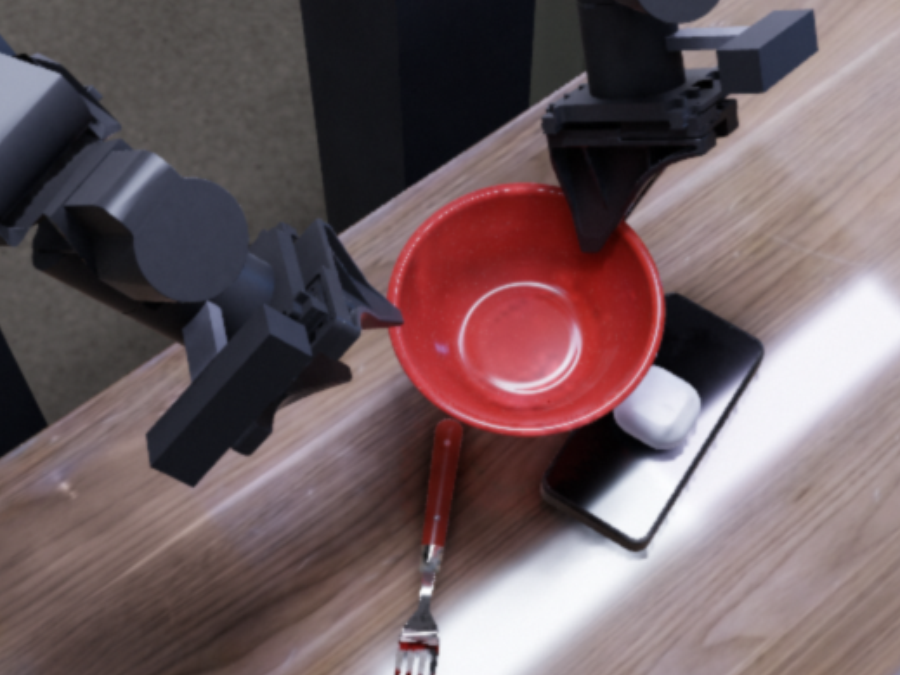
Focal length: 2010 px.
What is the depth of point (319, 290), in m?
1.019
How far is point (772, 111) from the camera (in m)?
1.433
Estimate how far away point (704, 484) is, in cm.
129.9
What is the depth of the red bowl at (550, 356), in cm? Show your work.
Physical size ≈ 16.2 cm
Edges: (403, 248), (644, 375)
Size in pixels = sqrt((644 - 403)^2 + (375 - 248)^2) = 272 px
Distance from the camera = focal length * physical size / size in pixels = 2010 * 16.2 / 272 = 119.7 cm
